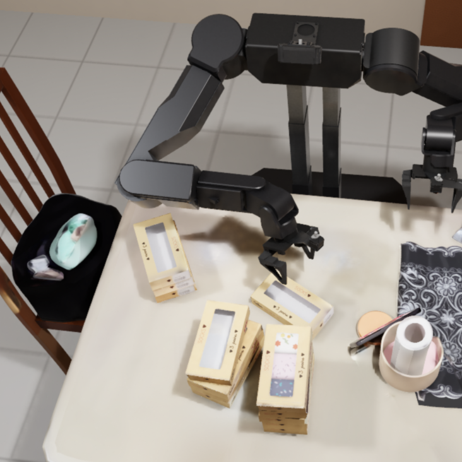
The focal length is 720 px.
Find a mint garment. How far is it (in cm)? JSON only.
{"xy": [72, 252], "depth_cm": 201.7}
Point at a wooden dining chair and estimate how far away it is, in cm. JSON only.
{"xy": [38, 135], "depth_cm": 205.9}
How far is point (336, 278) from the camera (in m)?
1.790
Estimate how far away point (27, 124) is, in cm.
201.3
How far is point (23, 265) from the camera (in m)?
2.002
